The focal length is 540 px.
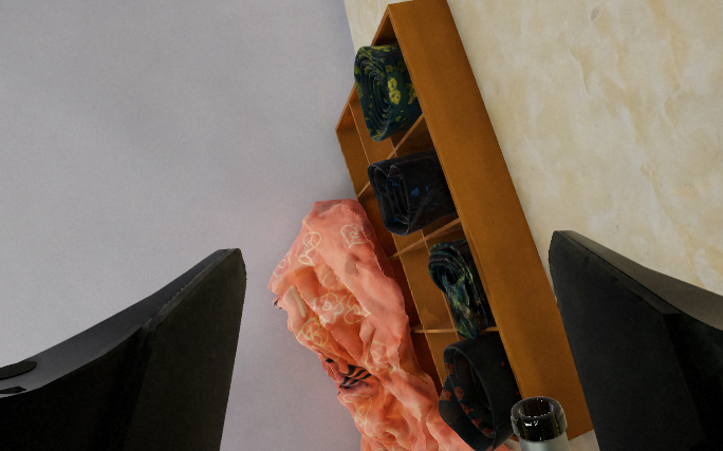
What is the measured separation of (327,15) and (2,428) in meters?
0.673

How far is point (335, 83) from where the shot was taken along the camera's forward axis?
0.686 meters

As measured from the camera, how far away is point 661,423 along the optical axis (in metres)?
0.091

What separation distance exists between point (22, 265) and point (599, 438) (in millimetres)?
655

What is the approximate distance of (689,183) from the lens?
0.256 m

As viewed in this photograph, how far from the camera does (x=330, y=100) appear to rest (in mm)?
687

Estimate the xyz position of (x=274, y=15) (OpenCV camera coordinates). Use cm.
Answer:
(-10.5, -25.5, 65.3)

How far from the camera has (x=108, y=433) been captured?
8.4cm

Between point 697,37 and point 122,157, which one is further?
point 122,157

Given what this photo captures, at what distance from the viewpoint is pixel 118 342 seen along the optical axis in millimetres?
89

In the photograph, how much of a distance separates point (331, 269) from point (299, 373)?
0.201 m

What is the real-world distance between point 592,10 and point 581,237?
0.666ft

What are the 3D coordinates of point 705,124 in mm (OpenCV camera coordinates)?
(156, -46, 240)

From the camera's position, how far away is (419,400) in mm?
558

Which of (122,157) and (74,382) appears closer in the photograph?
(74,382)

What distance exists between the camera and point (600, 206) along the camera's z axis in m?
0.319

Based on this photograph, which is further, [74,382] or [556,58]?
[556,58]
